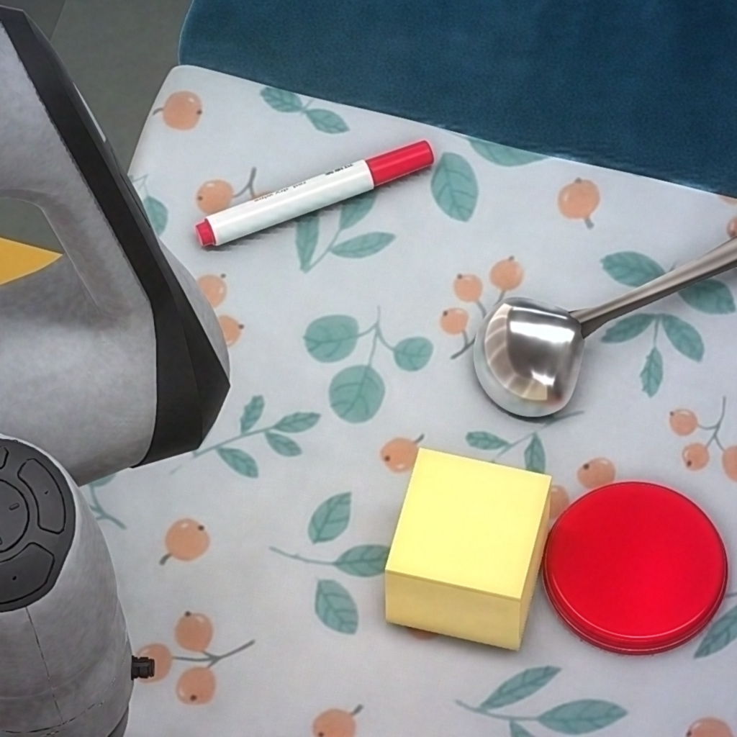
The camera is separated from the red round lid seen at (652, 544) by 1.52 m.
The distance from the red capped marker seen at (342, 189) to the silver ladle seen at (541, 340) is 0.16 m.
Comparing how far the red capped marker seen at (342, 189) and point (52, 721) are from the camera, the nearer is point (52, 721).
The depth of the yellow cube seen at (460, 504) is 1.47 m.
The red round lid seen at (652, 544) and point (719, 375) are 0.12 m apart.
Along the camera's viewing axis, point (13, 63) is 1.11 m out.
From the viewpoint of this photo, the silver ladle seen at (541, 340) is 1.55 m away.
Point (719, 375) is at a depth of 1.58 m.
